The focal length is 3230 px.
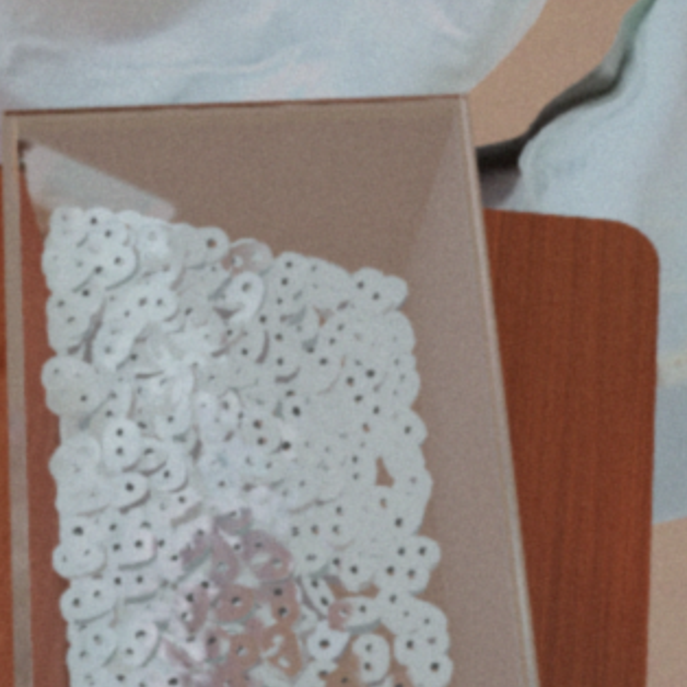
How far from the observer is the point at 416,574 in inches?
51.35

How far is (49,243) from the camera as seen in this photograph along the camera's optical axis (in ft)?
4.34

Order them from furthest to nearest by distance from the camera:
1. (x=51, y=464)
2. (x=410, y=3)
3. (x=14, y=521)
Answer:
(x=410, y=3) > (x=51, y=464) > (x=14, y=521)

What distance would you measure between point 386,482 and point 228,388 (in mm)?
77

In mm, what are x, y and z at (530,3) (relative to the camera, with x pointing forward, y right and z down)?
(1687, 98, -178)

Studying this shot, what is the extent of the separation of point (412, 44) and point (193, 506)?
0.47 metres

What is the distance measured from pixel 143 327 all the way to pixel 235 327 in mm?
47

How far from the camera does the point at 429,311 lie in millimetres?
1343

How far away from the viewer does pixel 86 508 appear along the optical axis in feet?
4.14

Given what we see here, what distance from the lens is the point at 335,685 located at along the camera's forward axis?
4.163 feet

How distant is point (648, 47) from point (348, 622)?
506 mm

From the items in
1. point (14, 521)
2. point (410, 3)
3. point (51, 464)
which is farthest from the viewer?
point (410, 3)

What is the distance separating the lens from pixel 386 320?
4.482 feet

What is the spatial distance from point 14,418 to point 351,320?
7.74 inches

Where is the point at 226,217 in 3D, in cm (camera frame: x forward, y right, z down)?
(135.1, -4.9, -5.3)

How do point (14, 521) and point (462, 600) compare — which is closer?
point (14, 521)

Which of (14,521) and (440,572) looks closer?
(14,521)

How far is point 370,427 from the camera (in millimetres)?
1340

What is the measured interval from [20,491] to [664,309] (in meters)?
0.56

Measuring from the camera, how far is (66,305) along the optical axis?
1312 millimetres

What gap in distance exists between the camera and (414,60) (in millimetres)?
1686

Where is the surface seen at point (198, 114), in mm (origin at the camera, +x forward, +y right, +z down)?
(1298, -58, -92)

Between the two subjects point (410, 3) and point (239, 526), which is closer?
point (239, 526)
